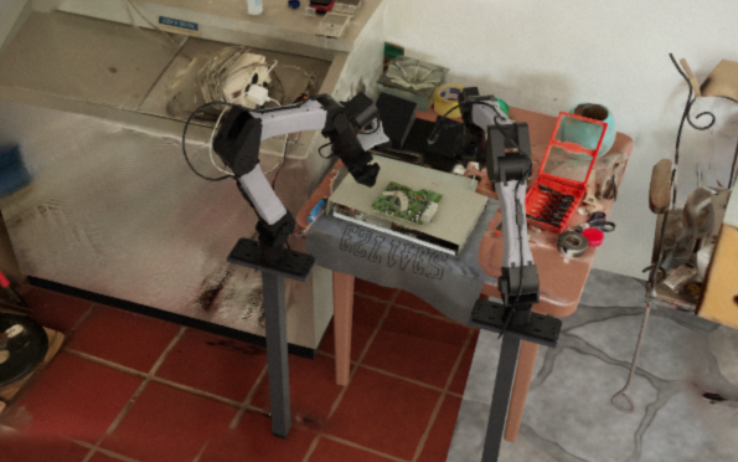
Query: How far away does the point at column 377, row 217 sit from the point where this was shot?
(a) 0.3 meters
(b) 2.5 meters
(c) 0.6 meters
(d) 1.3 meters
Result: (b) 2.5 meters
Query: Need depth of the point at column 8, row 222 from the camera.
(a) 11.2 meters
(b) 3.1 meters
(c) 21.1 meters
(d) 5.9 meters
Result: (b) 3.1 meters
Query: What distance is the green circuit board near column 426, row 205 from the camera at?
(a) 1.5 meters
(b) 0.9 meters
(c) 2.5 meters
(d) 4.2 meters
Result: (c) 2.5 meters
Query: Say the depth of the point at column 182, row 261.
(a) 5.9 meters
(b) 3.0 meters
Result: (b) 3.0 meters
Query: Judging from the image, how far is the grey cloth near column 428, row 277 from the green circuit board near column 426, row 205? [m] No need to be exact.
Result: 0.2 meters
